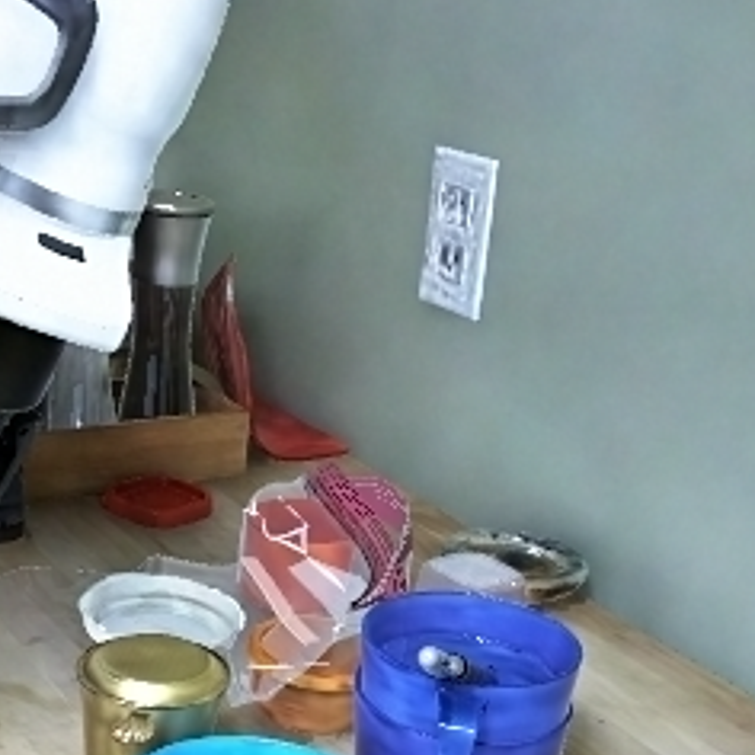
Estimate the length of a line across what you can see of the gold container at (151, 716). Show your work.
Real size ≈ 6.3 cm
Opposite edges: (83, 722), (217, 712)
Apparent size = √((217 - 83)² + (722 - 712)²) = 134 px
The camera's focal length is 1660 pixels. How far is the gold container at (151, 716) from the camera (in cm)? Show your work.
Depth = focal length · real size / apparent size = 1660 · 6.3 / 134 = 78.0 cm
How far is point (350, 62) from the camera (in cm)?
126.7
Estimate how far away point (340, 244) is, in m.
1.298
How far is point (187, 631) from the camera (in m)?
0.964
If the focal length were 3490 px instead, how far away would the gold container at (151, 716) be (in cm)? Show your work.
Depth = focal length · real size / apparent size = 3490 · 6.3 / 134 = 164.1 cm
